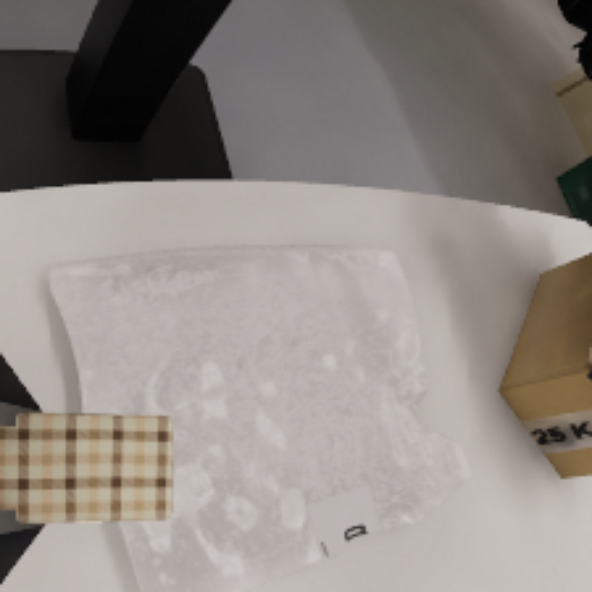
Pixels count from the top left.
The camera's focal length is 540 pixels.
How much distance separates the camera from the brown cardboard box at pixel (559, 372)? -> about 45.0 cm
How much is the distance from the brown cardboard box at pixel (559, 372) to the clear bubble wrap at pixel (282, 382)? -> about 27.2 cm
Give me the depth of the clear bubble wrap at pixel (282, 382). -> about 33.7 cm
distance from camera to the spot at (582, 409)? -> about 44.9 cm
